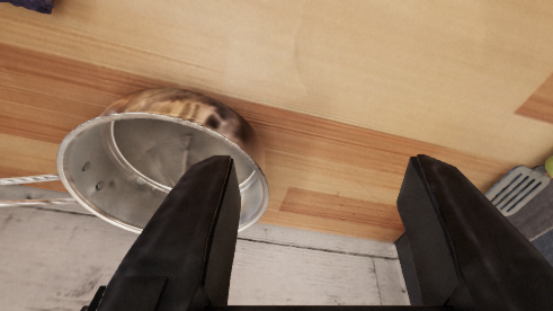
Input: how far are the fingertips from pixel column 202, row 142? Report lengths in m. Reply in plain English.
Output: Pixel column 202, row 142 is located 0.091 metres from the end effector's fingertips.
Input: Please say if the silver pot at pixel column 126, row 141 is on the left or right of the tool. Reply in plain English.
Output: Aligning the TCP with the silver pot requires a shift to the left.
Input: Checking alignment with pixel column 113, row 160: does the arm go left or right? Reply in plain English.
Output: Relative to the gripper, pixel column 113, row 160 is on the left.
